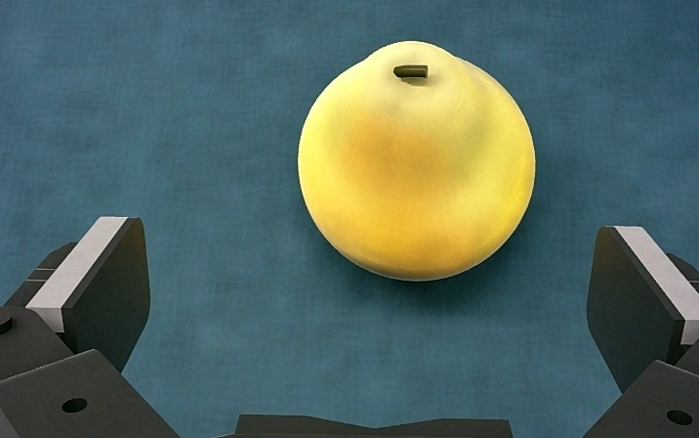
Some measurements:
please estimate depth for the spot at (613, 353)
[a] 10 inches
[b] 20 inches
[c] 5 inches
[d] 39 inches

[c]

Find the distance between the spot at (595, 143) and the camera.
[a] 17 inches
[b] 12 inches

[b]

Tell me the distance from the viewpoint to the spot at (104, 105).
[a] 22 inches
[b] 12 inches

[b]

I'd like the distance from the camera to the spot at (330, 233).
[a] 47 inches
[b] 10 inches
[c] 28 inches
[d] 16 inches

[b]

